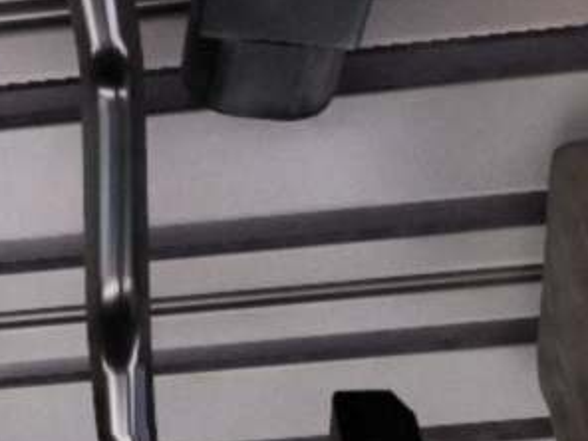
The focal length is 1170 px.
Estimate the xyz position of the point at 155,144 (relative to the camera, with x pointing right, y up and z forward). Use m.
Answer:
(-0.026, 0.015, 0.224)

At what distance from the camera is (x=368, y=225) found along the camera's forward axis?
0.253m

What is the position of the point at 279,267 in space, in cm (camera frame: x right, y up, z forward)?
(-0.3, -1.0, 25.1)

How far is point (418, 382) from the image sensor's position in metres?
0.284

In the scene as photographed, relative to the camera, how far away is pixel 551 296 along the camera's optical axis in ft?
0.805

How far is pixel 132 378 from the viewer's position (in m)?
0.172

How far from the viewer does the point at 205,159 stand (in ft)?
0.746

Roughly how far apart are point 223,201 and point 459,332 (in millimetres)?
77

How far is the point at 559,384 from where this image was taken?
0.838 ft

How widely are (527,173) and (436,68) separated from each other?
3.0 cm

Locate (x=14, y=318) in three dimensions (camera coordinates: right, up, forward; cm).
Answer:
(-6.2, -2.2, 25.7)

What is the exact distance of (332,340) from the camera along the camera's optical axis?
0.281 m

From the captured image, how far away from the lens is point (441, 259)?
0.831 ft

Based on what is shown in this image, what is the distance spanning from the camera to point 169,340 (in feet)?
0.870
